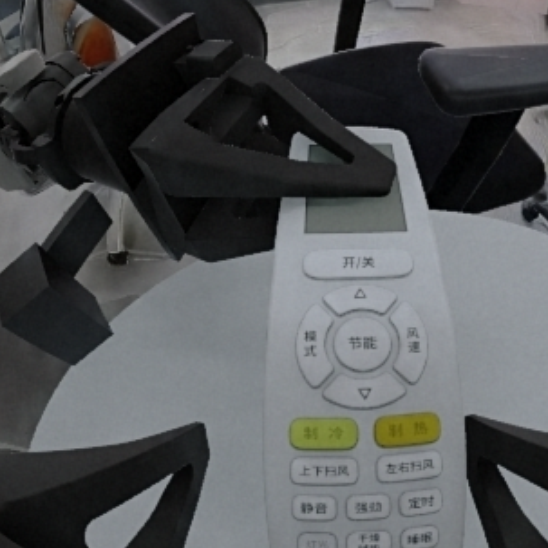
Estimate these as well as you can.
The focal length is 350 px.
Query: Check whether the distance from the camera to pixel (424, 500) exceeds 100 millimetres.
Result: No.
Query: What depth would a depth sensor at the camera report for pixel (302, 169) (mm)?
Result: 110 millimetres.
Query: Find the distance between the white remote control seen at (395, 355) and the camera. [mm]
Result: Approximately 86 millimetres.
